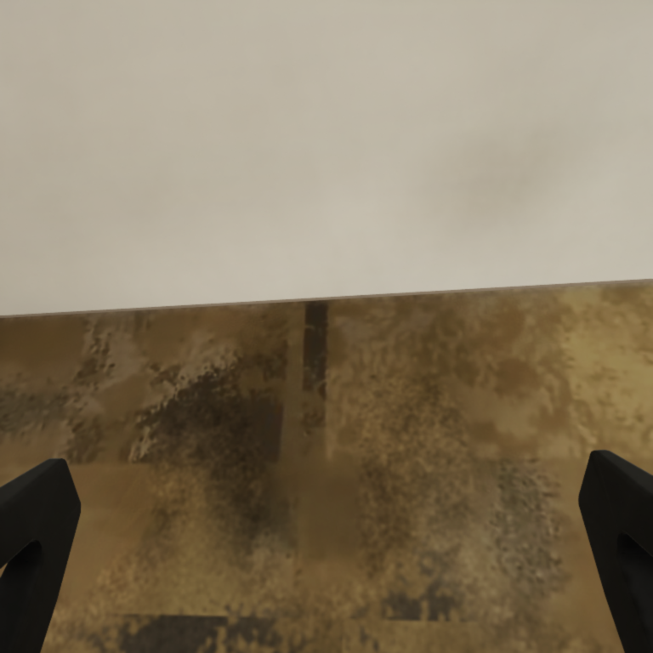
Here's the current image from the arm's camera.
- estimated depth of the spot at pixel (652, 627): 9 cm
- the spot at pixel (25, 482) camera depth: 10 cm
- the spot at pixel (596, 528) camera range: 10 cm
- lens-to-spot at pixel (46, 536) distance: 10 cm
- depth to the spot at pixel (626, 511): 9 cm
